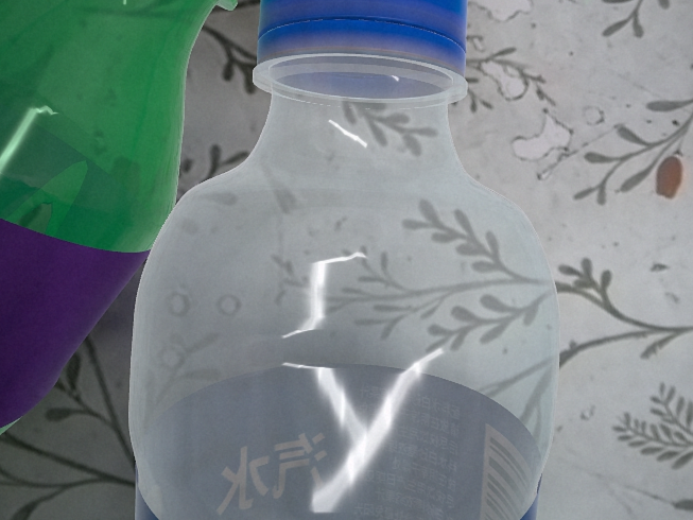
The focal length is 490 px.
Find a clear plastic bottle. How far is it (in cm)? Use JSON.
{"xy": [377, 385], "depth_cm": 4.5}
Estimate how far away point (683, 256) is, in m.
0.12
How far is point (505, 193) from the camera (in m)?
0.12
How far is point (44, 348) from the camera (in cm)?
7.5
